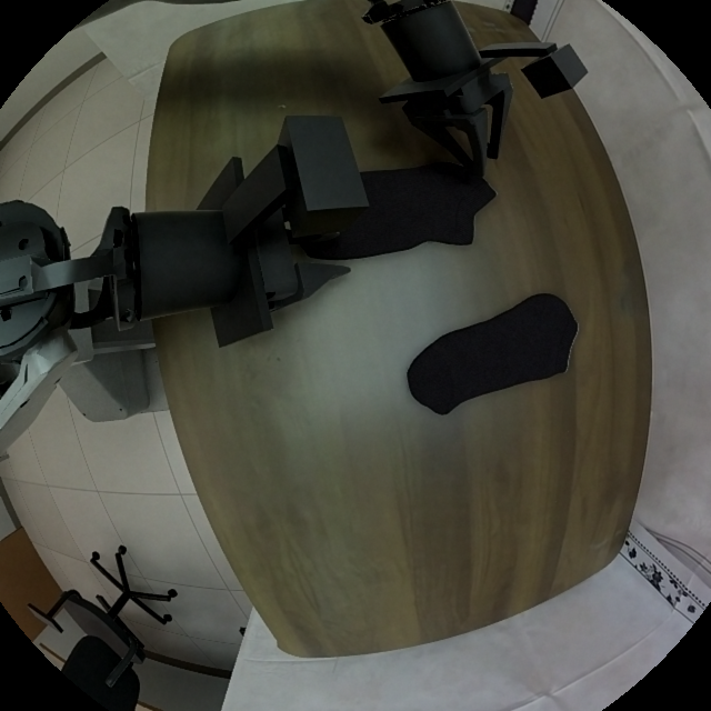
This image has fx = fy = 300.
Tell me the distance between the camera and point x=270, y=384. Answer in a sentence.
Point x=270, y=384 sits about 257 mm away.
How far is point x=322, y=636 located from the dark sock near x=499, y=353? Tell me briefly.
Best guess: 441 mm.
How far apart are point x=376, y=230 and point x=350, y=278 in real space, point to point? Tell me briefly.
~48 mm
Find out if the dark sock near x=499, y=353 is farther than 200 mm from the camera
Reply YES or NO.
YES
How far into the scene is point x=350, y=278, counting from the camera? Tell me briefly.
About 252 mm.
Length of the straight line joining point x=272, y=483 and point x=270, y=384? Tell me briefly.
Approximately 100 mm.
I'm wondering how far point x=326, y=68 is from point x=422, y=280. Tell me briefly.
Estimated: 282 mm.
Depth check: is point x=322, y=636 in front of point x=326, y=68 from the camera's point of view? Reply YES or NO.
NO
